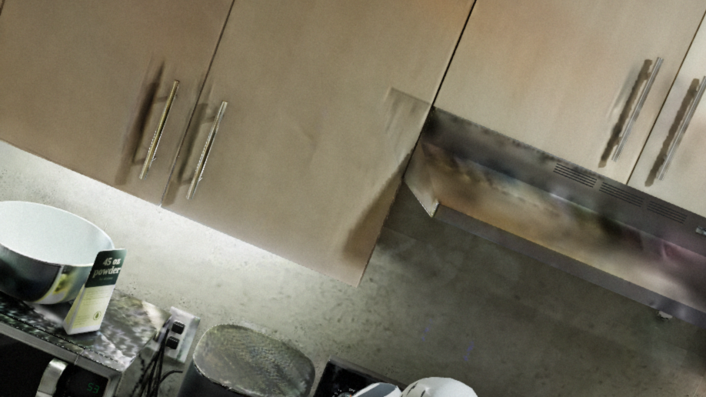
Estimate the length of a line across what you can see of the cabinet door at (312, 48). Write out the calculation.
Actual span ≈ 40.8 cm
Endpoints: (229, 15), (434, 98)
Apparent span = √((434 − 229)² + (98 − 15)²) = 221 px
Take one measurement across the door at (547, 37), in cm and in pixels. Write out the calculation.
Actual span ≈ 38.2 cm
Endpoints: (473, 7), (670, 87)
Apparent span = √((670 − 473)² + (87 − 7)²) = 213 px
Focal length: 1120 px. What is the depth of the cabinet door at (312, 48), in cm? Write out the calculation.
Distance from the camera = focal length × actual span ÷ apparent span = 1120 × 40.8 ÷ 221 = 206.8 cm
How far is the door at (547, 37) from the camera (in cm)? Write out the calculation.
Distance from the camera = focal length × actual span ÷ apparent span = 1120 × 38.2 ÷ 213 = 200.9 cm
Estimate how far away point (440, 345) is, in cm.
247.2
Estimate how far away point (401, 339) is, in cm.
247.9
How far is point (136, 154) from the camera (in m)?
2.136
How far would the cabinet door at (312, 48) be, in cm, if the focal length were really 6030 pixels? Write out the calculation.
Distance from the camera = focal length × actual span ÷ apparent span = 6030 × 40.8 ÷ 221 = 1113.2 cm
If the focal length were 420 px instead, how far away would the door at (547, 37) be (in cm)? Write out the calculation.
Distance from the camera = focal length × actual span ÷ apparent span = 420 × 38.2 ÷ 213 = 75.3 cm
